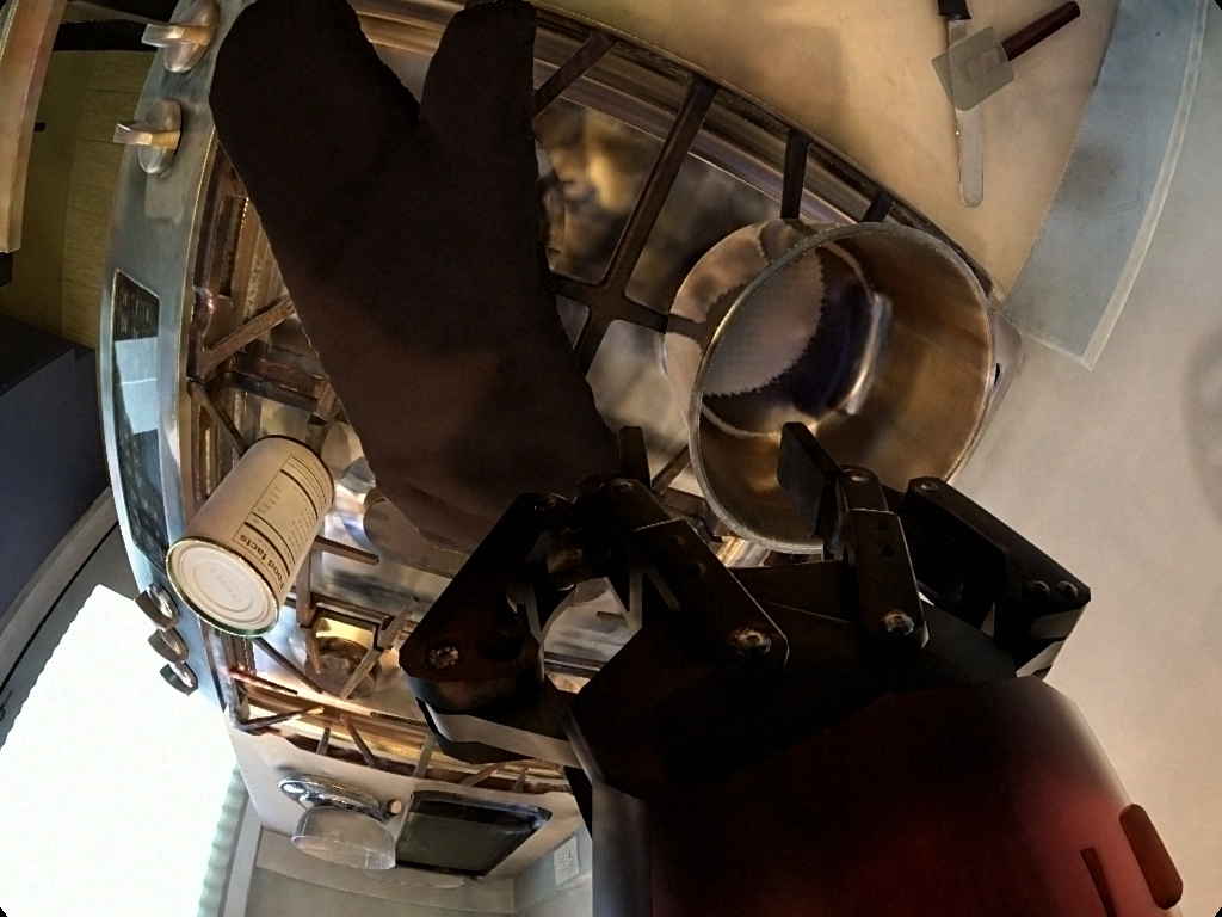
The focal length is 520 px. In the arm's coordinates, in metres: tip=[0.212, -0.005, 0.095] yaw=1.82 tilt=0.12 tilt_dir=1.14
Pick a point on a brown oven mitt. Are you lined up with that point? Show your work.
Brown oven mitt: pixel (448, 426)
Where the gripper would land: (638, 323)
Gap right in the picture ≈ -0.109 m
Gap up in the picture ≈ -0.035 m
Picture right, in the arm's axes = (cos(yaw), sin(yaw)) = (cos(1.82), sin(1.82)) = (-0.247, 0.969)
Picture up, in the arm's axes = (-sin(yaw), cos(yaw)) = (-0.969, -0.247)
Move = gap right × picture right + gap up × picture up = -0.109 × (-0.247, 0.969) + (-0.035) × (-0.969, -0.247) = (0.061, -0.097) m
Goal = tip + move = (0.212, -0.005) + (0.061, -0.097) = (0.273, -0.102) m
Length of the move = √(0.061² + (-0.097)²) = 0.115 m
Lined up (within 0.02 m)? 0.115 ≥ 0.02, so no
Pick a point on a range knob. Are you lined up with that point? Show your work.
Range knob: pixel (166, 134)
Where the gripper would land: (638, 323)
Gap right in the picture ≈ -0.283 m
Gap up in the picture ≈ 0.164 m
Picture right, in the arm's axes = (cos(yaw), sin(yaw)) = (cos(1.82), sin(1.82)) = (-0.247, 0.969)
Picture up, in the arm's axes = (-sin(yaw), cos(yaw)) = (-0.969, -0.247)
Move = gap right × picture right + gap up × picture up = -0.283 × (-0.247, 0.969) + 0.164 × (-0.969, -0.247) = (-0.089, -0.315) m
Goal = tip + move = (0.212, -0.005) + (-0.089, -0.315) = (0.123, -0.320) m
Length of the move = √((-0.089)² + (-0.315)²) = 0.327 m
Lined up (within 0.02 m)? 0.327 ≥ 0.02, so no
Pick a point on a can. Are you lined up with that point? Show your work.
Can: pixel (252, 543)
Where the gripper would land: (638, 323)
Gap right in the picture ≈ -0.218 m
Gap up in the picture ≈ -0.063 m
Picture right, in the arm's axes = (cos(yaw), sin(yaw)) = (cos(1.82), sin(1.82)) = (-0.247, 0.969)
Picture up, in the arm's axes = (-sin(yaw), cos(yaw)) = (-0.969, -0.247)
Move = gap right × picture right + gap up × picture up = -0.218 × (-0.247, 0.969) + (-0.063) × (-0.969, -0.247) = (0.115, -0.196) m
Goal = tip + move = (0.212, -0.005) + (0.115, -0.196) = (0.327, -0.201) m
Length of the move = √(0.115² + (-0.196)²) = 0.227 m
Lined up (within 0.02 m)? 0.227 ≥ 0.02, so no
